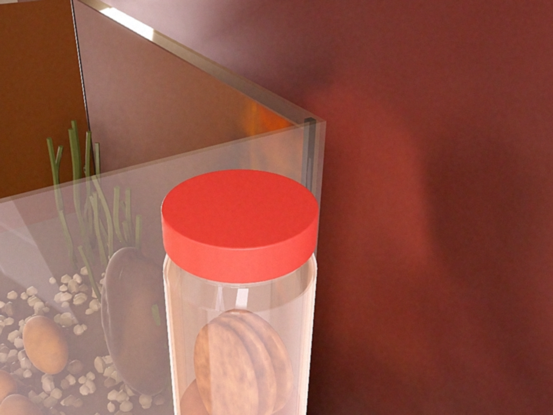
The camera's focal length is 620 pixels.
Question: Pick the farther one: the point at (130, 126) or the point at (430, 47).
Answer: point at (130, 126)

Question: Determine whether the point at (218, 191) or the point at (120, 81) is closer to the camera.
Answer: point at (218, 191)

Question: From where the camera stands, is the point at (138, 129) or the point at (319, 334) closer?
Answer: point at (319, 334)

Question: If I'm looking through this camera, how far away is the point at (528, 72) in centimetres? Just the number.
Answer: 31.8

